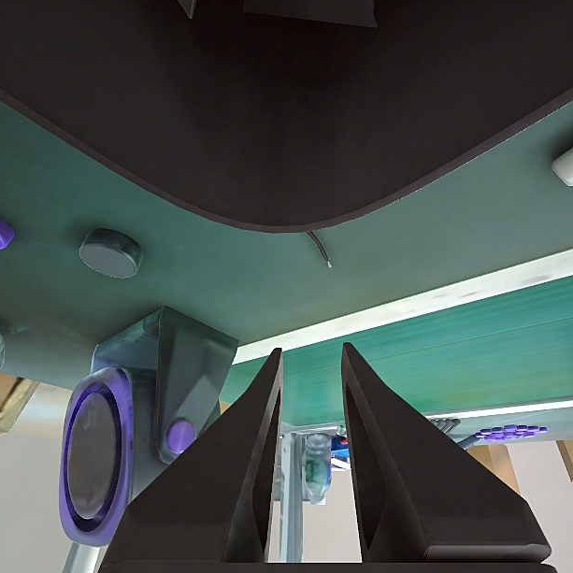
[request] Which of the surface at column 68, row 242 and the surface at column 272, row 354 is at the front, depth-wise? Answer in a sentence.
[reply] Pretty sure it's the surface at column 272, row 354.
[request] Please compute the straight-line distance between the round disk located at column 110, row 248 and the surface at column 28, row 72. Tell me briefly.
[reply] Around 17.5 centimetres.
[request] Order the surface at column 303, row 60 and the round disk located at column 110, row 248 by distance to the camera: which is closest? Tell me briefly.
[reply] Looks like the surface at column 303, row 60.
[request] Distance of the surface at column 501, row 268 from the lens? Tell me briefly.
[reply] 23.8 centimetres or so.
